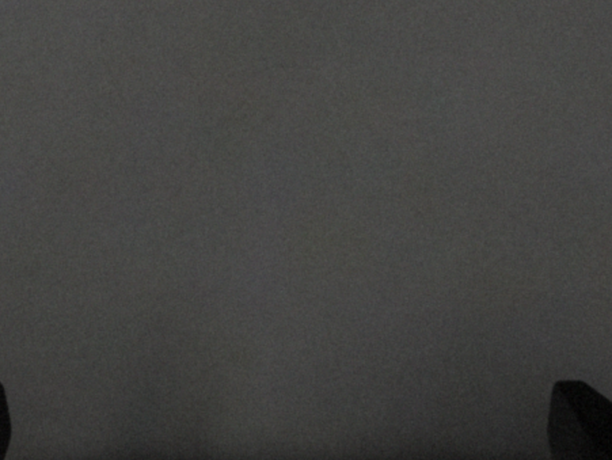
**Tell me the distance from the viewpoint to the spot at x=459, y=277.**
17.9cm

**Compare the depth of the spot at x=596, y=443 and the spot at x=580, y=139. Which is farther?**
the spot at x=580, y=139

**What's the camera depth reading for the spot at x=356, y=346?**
17.9cm

